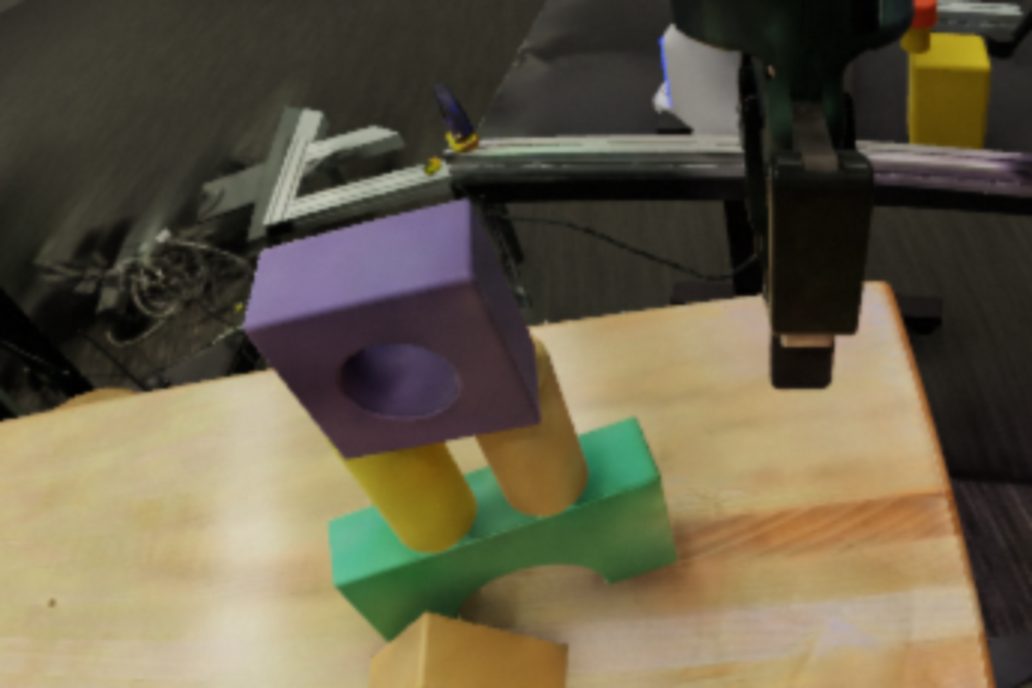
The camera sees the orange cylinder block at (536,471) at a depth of 33.4 cm.
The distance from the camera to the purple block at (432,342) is 25.6 cm.
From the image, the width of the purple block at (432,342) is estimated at 8.1 cm.
